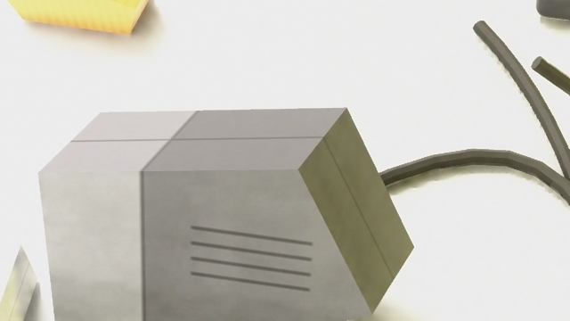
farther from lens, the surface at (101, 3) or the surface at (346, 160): The surface at (101, 3).
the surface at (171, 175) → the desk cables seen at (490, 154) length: 14.0 cm.
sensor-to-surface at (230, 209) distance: 57.9 cm.
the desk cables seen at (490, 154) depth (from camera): 68.0 cm.
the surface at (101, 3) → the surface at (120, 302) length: 12.7 cm.
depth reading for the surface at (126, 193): 58.1 cm.
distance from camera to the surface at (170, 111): 61.0 cm.
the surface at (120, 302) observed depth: 61.2 cm.
